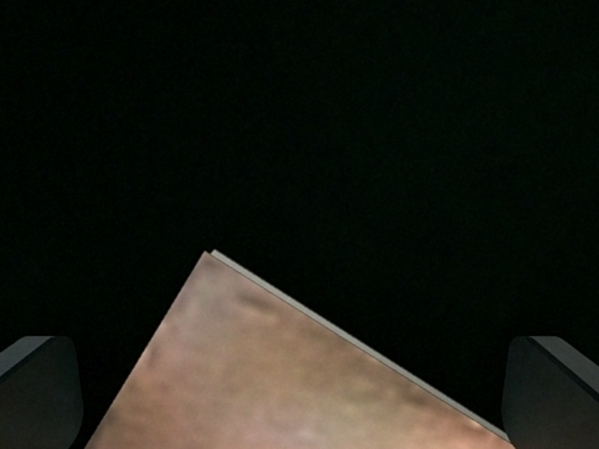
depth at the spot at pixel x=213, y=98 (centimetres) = 6.8
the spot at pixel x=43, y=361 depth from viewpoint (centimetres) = 6.5
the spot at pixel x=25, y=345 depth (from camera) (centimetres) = 6.6
